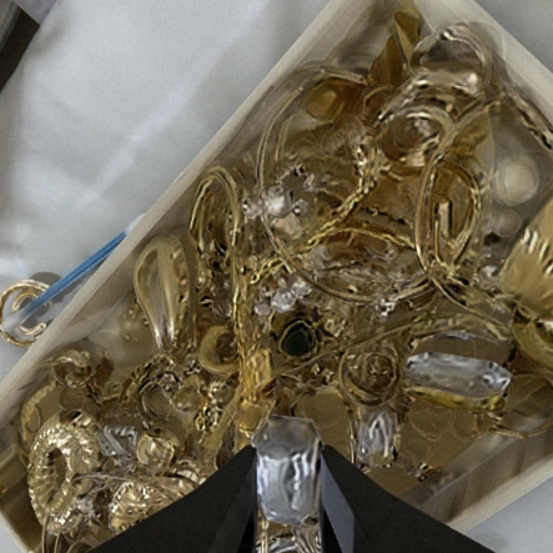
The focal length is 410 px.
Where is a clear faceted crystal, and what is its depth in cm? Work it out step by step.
Position in the image: (290, 494)
Opposite edges: (282, 524), (289, 417)
Apparent size = √((289 − 282)² + (524 − 417)²) = 107 px
Actual size ≈ 2.5 cm
Depth = focal length × actual size / apparent size = 410 × 2.5 / 107 = 9.6 cm
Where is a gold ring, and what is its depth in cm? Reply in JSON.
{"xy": [5, 297], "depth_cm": 15.5}
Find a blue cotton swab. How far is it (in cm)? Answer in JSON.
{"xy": [106, 251], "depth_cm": 14.1}
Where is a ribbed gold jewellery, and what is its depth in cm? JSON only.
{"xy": [43, 478], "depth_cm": 14.6}
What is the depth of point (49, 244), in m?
0.154
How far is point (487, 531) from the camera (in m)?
0.122
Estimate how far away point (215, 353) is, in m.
0.131
